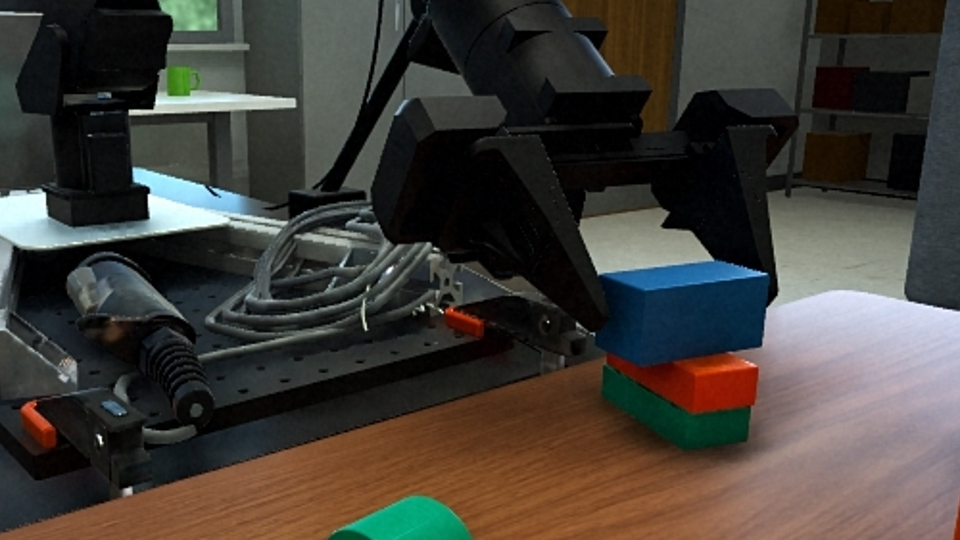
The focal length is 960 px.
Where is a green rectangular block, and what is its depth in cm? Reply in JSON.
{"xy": [694, 437], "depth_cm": 35.0}
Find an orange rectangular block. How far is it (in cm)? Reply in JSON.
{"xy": [719, 371], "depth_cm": 34.5}
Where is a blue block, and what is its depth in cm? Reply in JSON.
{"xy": [661, 304], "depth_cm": 34.5}
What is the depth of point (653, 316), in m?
0.344
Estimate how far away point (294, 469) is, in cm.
33.7
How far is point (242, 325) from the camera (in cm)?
59.8
